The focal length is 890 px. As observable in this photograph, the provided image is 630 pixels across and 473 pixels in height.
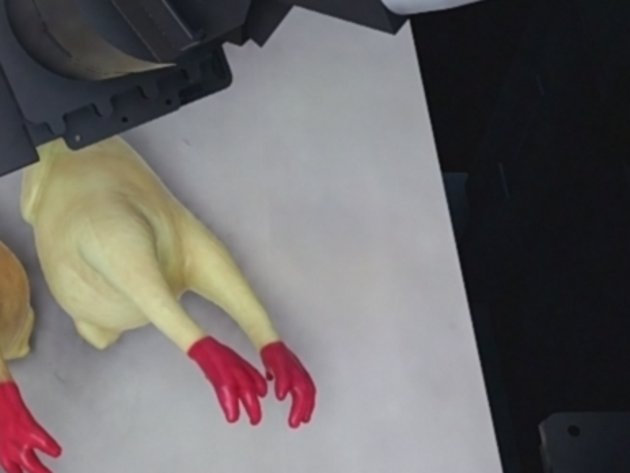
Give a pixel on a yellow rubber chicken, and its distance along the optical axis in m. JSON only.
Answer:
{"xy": [140, 258], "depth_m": 0.402}

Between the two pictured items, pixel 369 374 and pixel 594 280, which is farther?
pixel 594 280

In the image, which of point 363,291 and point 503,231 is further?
point 503,231

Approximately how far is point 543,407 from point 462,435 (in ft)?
1.611

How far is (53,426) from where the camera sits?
447 millimetres

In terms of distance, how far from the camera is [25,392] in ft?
1.495

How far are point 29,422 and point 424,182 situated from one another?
0.981 ft

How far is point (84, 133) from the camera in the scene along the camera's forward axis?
1.159ft

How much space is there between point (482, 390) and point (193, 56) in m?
0.291

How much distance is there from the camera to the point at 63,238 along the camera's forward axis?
42.9 cm

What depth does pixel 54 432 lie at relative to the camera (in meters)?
0.445

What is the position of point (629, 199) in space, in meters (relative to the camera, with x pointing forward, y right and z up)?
(0.743, 0.260, 0.031)

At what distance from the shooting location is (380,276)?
20.40 inches

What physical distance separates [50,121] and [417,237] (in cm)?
25.8

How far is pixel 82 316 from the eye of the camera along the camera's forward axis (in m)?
0.443

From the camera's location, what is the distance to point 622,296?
0.752m

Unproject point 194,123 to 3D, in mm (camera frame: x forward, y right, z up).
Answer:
(571, -77, 72)

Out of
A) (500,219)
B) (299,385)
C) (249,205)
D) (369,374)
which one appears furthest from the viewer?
(500,219)
